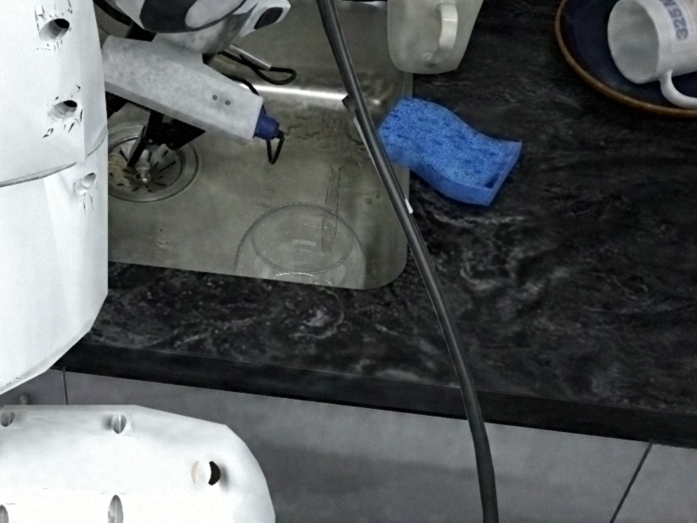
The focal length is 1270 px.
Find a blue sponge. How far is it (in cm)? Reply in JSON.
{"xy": [470, 163], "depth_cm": 109.8}
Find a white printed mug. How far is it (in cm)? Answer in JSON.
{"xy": [689, 12], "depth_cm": 113.6}
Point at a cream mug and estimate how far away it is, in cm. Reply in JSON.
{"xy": [445, 15], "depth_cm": 111.0}
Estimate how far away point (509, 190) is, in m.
1.108
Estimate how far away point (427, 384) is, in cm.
96.9
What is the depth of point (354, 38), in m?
1.340
